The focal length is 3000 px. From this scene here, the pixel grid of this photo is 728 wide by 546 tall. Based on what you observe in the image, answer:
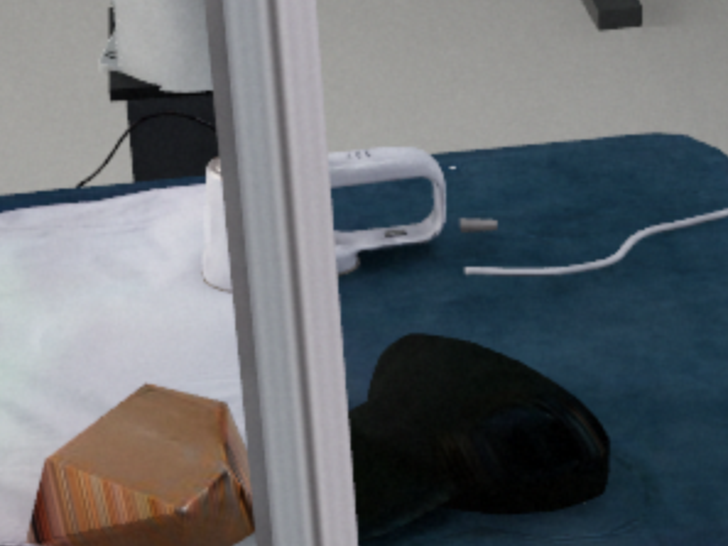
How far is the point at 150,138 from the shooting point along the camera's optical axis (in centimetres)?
277.8

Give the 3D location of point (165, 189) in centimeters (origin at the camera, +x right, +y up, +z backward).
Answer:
(-17.1, 7.2, -258.5)

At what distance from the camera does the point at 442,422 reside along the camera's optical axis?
2.097 metres

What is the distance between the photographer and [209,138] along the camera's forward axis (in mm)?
2782

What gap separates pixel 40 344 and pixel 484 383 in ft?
1.360

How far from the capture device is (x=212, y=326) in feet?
7.733

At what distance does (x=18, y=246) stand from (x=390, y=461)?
52.8 centimetres

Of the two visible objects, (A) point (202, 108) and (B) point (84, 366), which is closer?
(B) point (84, 366)

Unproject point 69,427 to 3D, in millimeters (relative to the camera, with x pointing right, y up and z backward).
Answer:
(-219, -115, -2227)

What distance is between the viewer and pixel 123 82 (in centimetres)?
277.7

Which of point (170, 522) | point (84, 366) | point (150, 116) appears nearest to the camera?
point (170, 522)

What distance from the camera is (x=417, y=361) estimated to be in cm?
215.0

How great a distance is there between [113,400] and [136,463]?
203mm

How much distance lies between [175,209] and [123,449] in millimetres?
499

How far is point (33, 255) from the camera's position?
248.3 cm

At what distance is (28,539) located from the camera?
2085mm

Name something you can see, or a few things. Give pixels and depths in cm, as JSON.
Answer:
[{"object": "brown box", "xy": [153, 490], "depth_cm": 202.9}, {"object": "black cap", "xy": [449, 392], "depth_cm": 210.7}, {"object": "white handheld appliance", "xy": [388, 165], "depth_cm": 240.5}]

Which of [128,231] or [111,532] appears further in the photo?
[128,231]
